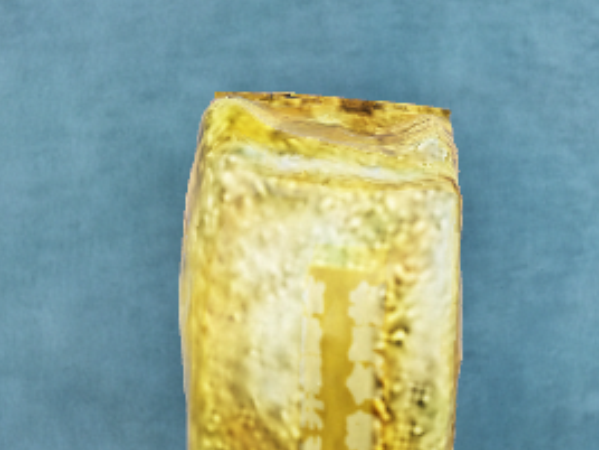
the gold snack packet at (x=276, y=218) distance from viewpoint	11.2 centimeters
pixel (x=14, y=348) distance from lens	18.4 centimeters
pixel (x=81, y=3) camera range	18.8 centimeters
